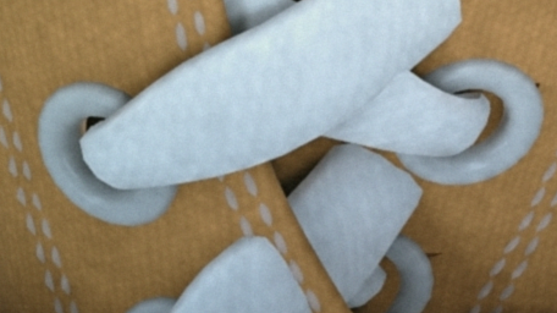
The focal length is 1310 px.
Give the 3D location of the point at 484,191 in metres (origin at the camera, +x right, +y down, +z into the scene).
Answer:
(0.016, 0.003, 0.101)

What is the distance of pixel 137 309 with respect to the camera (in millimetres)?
100

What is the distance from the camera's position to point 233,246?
0.310 feet

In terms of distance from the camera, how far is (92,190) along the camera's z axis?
0.097 meters

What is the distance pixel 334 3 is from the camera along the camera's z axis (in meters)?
0.085

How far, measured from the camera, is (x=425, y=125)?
92 millimetres

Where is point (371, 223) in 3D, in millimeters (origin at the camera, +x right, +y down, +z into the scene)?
(7, 5, 98)

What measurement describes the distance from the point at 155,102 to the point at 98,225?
16mm

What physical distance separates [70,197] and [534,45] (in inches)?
1.42

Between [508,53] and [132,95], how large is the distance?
27mm

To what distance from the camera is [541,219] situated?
4.10 inches

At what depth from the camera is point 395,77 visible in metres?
0.090

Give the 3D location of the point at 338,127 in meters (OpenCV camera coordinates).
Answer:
(0.004, -0.002, 0.092)

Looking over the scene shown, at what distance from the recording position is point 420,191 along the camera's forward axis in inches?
3.97

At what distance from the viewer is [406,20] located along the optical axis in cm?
8.8
